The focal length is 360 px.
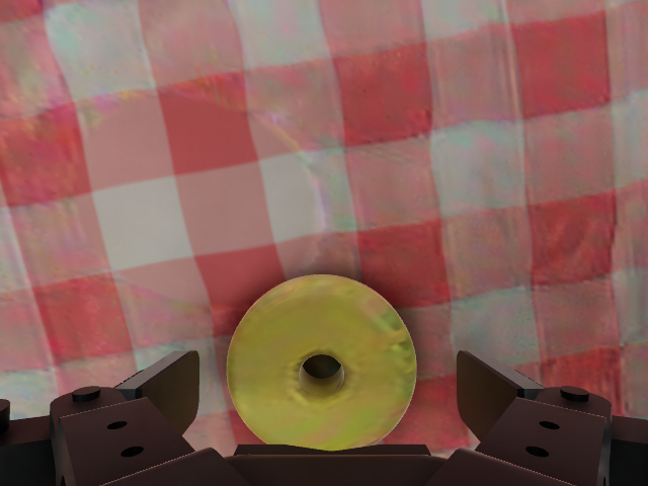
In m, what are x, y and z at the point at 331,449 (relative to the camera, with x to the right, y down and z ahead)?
(0.003, 0.074, 0.127)

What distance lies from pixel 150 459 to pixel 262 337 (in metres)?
0.08

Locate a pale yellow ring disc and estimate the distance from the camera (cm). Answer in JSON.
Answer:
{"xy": [335, 423], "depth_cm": 12.6}

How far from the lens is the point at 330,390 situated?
12.8 centimetres

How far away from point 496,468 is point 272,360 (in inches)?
3.74

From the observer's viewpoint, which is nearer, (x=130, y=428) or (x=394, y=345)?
(x=130, y=428)

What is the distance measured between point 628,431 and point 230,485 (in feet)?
0.26

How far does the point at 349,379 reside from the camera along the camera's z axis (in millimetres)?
124

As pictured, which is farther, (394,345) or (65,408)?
(394,345)

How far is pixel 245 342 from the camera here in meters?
0.12

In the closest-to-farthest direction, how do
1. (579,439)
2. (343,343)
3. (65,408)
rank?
(579,439) < (65,408) < (343,343)

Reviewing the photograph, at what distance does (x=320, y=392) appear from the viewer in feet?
0.42

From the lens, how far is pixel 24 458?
0.213 feet

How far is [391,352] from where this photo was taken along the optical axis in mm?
122

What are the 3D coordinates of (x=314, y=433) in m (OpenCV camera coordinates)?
(-0.003, 0.068, 0.126)

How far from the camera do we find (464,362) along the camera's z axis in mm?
111

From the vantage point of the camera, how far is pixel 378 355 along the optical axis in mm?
122
